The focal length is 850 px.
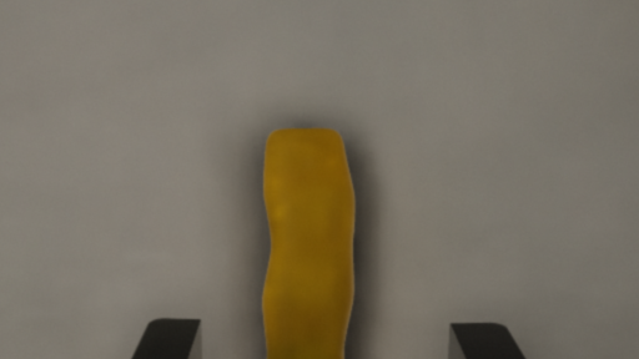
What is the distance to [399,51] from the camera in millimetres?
147

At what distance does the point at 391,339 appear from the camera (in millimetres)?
141

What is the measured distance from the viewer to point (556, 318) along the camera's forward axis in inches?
5.60

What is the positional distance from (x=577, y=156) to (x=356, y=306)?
45mm

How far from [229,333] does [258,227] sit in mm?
18

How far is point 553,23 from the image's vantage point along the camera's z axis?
0.485ft

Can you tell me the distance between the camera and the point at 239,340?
141mm

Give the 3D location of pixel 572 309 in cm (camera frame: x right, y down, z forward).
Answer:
(4.2, 2.2, 14.2)

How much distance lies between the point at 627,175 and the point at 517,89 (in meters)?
0.024

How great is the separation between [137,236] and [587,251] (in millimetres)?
75

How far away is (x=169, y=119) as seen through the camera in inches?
5.71

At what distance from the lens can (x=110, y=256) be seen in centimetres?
14.2

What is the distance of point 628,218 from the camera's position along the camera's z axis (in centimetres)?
14.4

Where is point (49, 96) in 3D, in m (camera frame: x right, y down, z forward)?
(-0.046, -0.014, 0.145)
